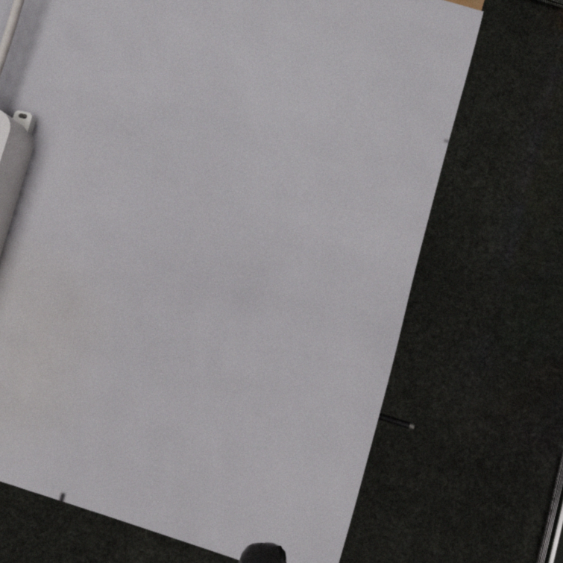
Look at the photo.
Pick the nearer of the white power cord located at (17,9) and the point at (459,113).

the white power cord located at (17,9)

Depth-wise, which is further back, the point at (417,138) or the point at (152,562)?

the point at (152,562)

What is the distance between the camera and the point at (101,396), in centimeters?

roughly 32.9 cm

distance from the point at (101,396) to the white power cord located at (17,9), in centimeters?

roughly 32.7 cm

